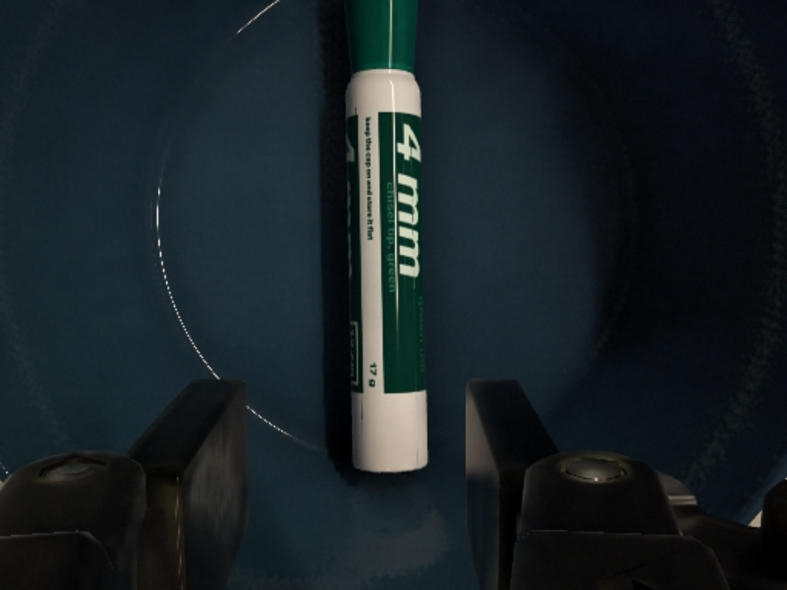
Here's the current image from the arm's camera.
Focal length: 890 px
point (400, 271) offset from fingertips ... 0.7 cm right; 1.4 cm up; 8.4 cm forward
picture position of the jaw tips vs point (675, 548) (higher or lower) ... higher
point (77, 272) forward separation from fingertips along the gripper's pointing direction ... 7.6 cm
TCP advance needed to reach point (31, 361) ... 5.5 cm
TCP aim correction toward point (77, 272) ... 6.4 cm left; 1.5 cm up
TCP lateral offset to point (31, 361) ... 6.7 cm left
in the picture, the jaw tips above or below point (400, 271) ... below
